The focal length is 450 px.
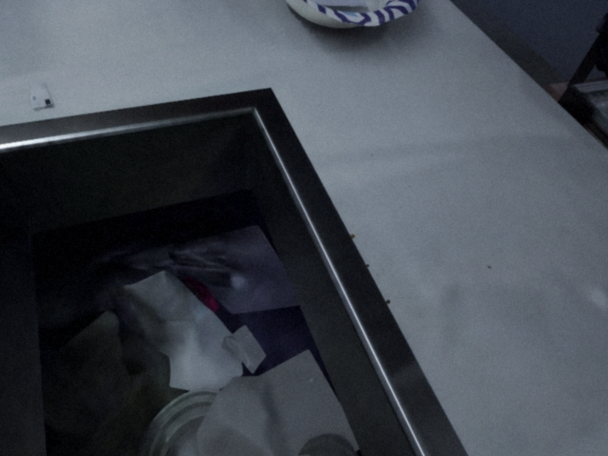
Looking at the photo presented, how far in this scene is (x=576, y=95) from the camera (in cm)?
45.7

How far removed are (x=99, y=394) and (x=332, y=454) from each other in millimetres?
187

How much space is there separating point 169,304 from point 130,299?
3.3 cm

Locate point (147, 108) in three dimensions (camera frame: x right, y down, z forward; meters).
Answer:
(-0.095, -0.073, 0.272)

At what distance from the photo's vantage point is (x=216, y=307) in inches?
17.13

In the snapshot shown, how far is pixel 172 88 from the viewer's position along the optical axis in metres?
0.29

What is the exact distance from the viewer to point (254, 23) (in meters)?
0.34

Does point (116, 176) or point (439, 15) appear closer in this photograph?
point (116, 176)

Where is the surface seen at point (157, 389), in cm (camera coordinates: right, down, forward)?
(-11.8, 13.0, 35.9)

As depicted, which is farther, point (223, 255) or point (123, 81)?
point (223, 255)

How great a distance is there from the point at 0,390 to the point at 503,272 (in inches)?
9.58

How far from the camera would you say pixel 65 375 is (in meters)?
0.36

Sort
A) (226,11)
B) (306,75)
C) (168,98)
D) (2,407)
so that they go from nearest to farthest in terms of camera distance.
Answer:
1. (2,407)
2. (168,98)
3. (306,75)
4. (226,11)

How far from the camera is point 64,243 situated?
41.9cm

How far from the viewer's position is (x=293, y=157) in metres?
0.26

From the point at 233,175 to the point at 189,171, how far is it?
33mm

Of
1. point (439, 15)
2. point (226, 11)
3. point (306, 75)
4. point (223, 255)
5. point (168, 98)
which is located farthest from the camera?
point (223, 255)

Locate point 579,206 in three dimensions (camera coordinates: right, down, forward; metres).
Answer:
(0.165, -0.013, 0.266)

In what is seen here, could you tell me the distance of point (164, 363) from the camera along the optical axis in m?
0.38

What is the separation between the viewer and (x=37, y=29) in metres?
0.31

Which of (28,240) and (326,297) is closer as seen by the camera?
(326,297)

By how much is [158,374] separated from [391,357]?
0.792ft

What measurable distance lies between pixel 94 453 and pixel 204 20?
0.33 meters
